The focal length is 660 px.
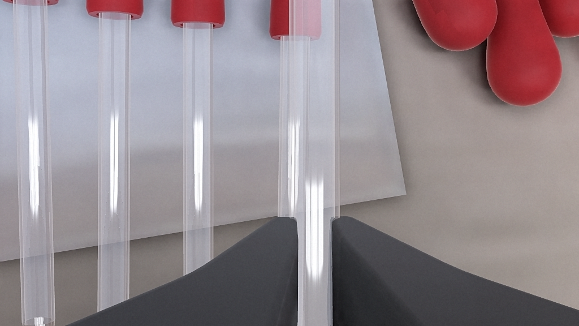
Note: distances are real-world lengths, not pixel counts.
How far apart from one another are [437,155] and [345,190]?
0.02 meters

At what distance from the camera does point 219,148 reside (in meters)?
0.14

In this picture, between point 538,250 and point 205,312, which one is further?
point 538,250

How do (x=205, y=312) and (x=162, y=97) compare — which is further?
(x=162, y=97)

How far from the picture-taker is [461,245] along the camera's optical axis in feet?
0.49

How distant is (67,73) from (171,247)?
0.132 feet

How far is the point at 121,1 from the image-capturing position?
0.12 meters

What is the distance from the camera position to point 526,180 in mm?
153

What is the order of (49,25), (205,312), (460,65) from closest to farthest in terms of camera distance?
(205,312), (49,25), (460,65)

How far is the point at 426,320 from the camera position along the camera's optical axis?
0.04 m

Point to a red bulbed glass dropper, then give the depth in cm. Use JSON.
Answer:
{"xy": [200, 147], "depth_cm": 12.9}

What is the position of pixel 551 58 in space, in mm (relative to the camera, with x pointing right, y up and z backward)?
(55, 22, -137)

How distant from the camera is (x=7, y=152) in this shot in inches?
5.01

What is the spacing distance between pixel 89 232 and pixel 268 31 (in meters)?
0.06

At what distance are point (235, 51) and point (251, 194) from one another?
0.03 m

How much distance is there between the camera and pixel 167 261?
136mm

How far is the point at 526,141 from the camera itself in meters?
0.15

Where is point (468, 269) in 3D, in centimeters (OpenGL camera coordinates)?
(4.1, -2.4, -14.9)
